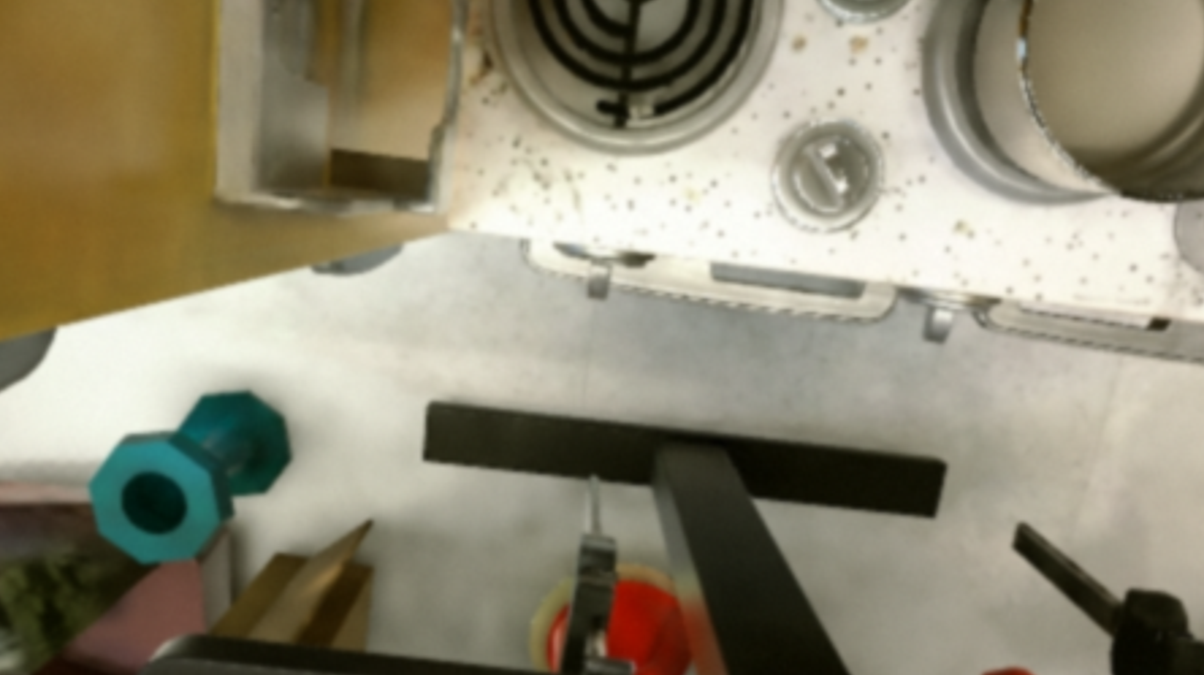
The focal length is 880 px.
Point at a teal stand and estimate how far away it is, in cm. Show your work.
Position in the image: (210, 462)
Edge pixels: (151, 431), (232, 516)
Size in pixels = √((232 - 151)² + (516 - 431)²) = 117 px
Real size ≈ 11.3 cm
Distance = focal length × real size / size in pixels = 880 × 11.3 / 117 = 85.0 cm
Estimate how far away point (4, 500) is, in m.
0.976
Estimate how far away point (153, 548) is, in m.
0.860
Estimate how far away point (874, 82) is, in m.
0.411
